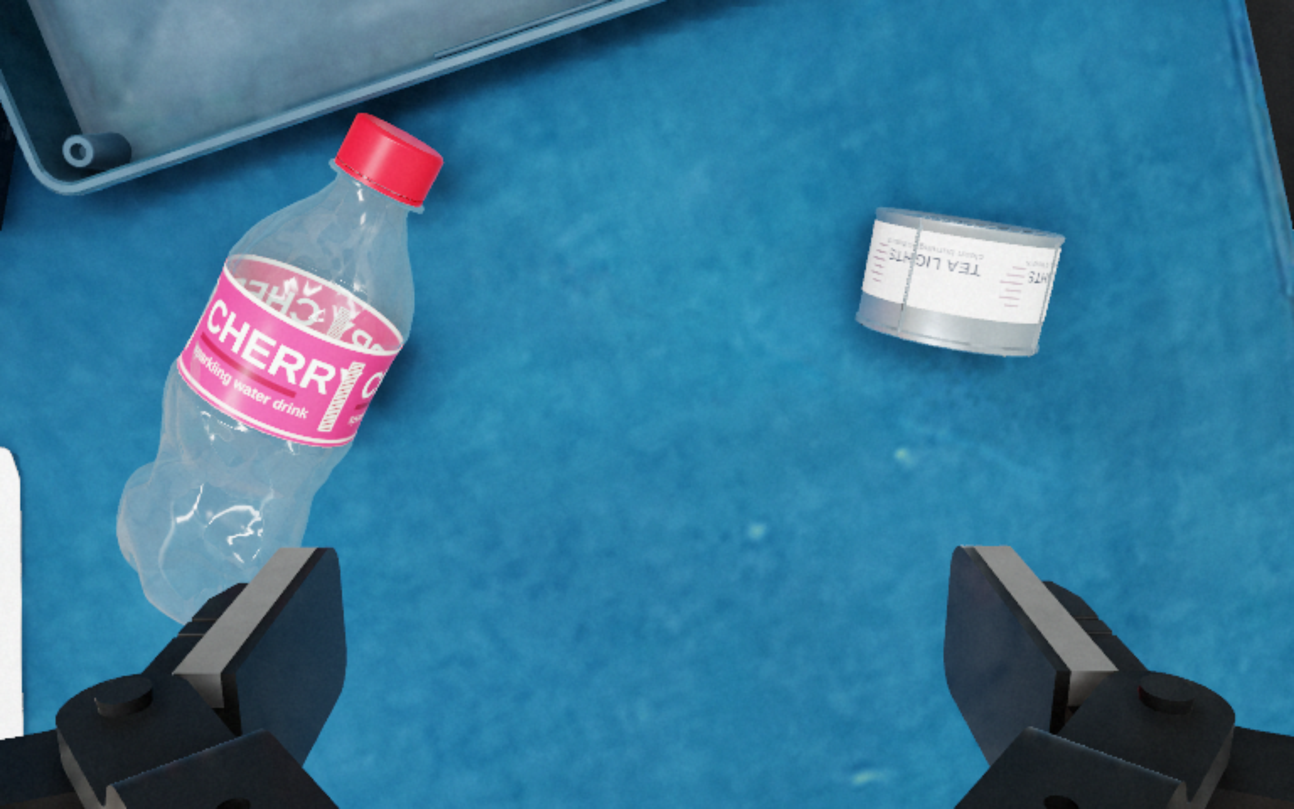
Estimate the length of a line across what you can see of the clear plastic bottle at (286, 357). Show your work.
Actual size ~ 14.8 cm
Edge pixels: (157, 608), (373, 189)
Size in the image = sqrt((373 - 157)**2 + (608 - 189)**2) = 471 px
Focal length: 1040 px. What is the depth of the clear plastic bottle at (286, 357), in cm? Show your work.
Depth = focal length * actual size / size in the image = 1040 * 14.8 / 471 = 32.7 cm
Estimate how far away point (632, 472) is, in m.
0.383
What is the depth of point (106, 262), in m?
0.363
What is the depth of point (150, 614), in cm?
39.6
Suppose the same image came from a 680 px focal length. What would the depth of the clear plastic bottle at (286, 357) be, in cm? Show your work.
Depth = focal length * actual size / size in the image = 680 * 14.8 / 471 = 21.4 cm
